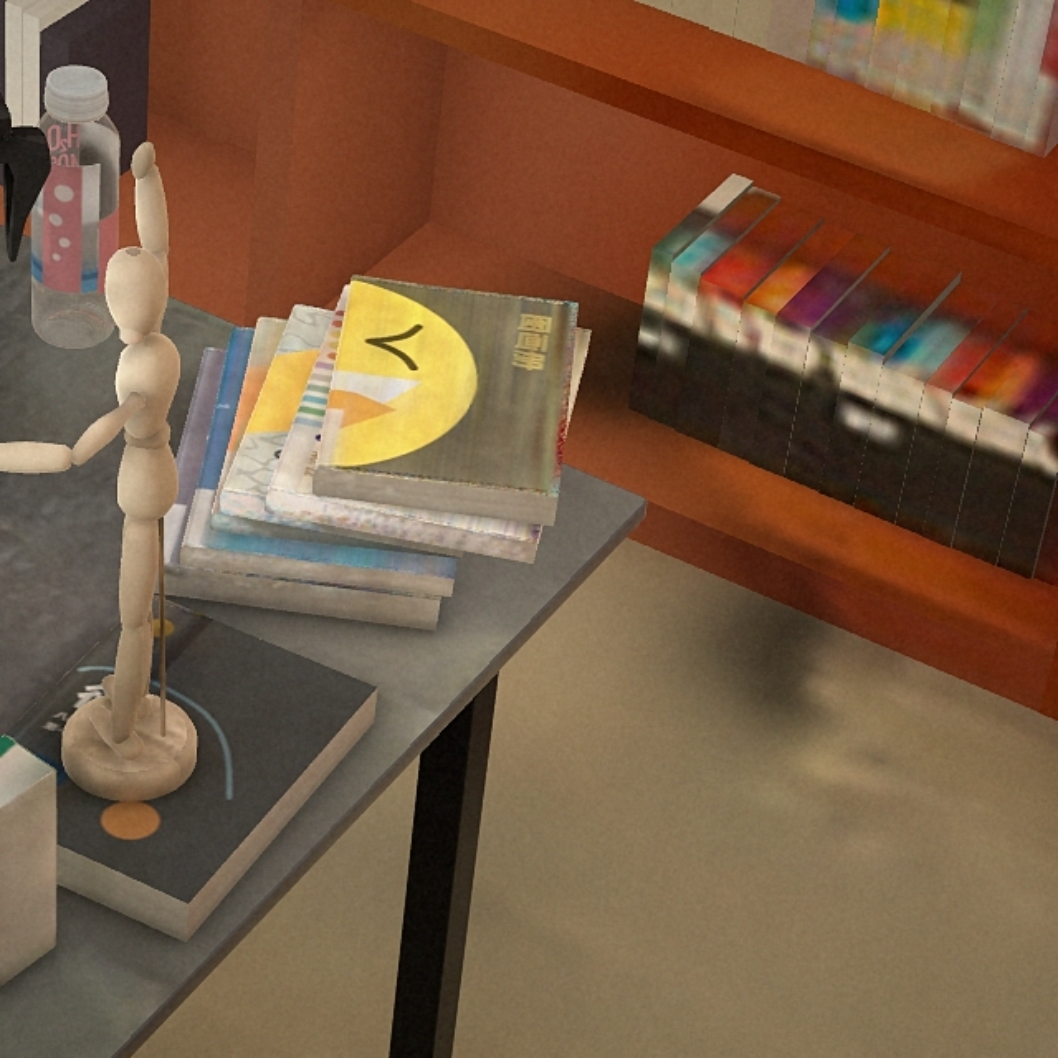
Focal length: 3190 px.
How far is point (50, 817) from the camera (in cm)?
164.4
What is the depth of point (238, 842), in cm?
174.6
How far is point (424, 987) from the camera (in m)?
2.280
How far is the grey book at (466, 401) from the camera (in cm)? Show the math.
Real span ≈ 14.6 cm
Edge pixels: (330, 385), (566, 414)
Apparent span = √((566 - 330)² + (414 - 385)²) = 238 px
Depth = focal length · real span / apparent span = 3190 · 14.6 / 238 = 195.7 cm
